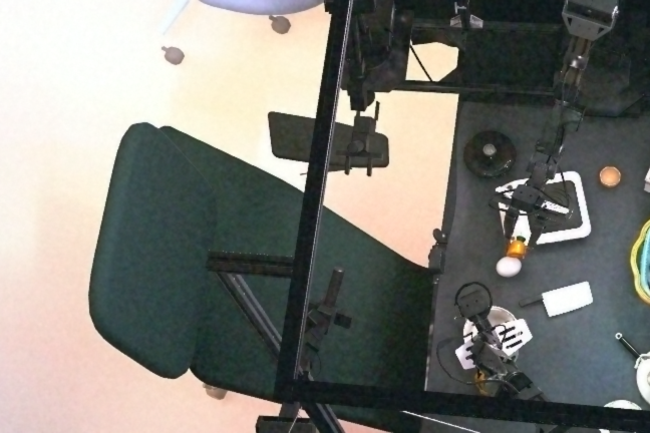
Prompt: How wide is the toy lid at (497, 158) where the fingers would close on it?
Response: 0.12 m

